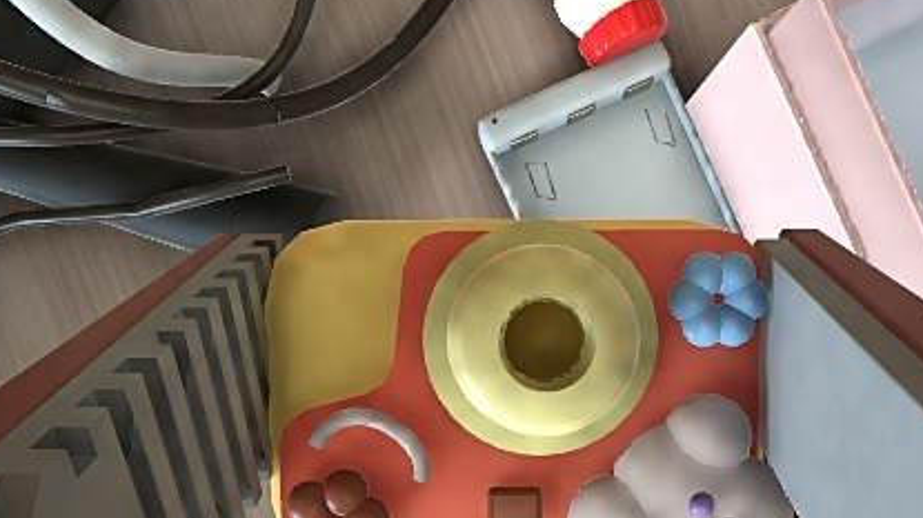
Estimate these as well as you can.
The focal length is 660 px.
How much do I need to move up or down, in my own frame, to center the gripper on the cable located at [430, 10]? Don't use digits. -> Three centimetres up.
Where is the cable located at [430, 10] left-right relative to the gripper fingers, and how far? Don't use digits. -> Two centimetres left.
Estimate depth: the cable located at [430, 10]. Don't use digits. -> Seventeen centimetres.
